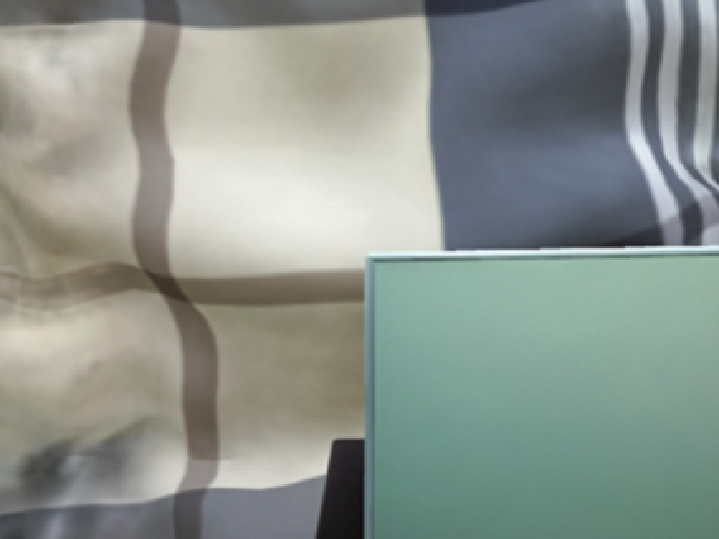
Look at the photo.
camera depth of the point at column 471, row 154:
24.1 cm
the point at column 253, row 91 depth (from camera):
25.2 cm
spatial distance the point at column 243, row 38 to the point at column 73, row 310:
9.2 cm
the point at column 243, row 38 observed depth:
25.1 cm
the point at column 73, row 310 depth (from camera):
25.6 cm
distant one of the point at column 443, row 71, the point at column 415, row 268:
the point at column 443, row 71
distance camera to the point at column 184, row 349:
25.9 cm
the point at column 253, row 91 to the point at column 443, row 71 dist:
5.5 cm
